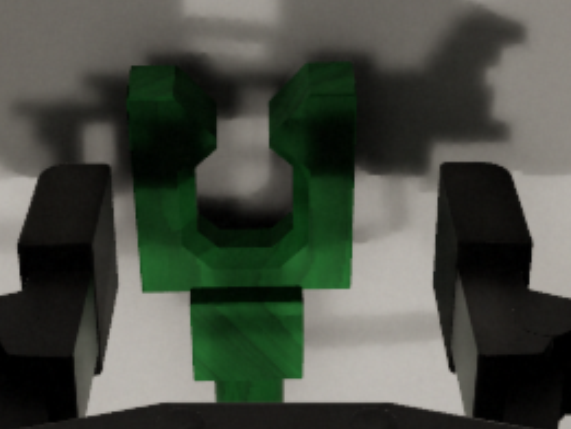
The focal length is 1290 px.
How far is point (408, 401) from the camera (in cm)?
20.1
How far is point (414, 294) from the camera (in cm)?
19.0
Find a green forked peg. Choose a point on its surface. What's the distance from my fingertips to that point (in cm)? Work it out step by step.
Where the fingertips would meet: at (275, 229), depth: about 15.8 cm
Green forked peg: at (300, 254), depth: about 17.0 cm
Forward = object depth - fingertip depth = 17.0 - 15.8 = 1.2 cm
Right of the fingertips: about 0.3 cm
Down from the fingertips: about 0.4 cm
Distance = sqrt(forward^2 + right^2 + down^2) = sqrt(1.2^2 + 0.3^2 + 0.4^2) = 1.3 cm
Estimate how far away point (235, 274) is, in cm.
17.1
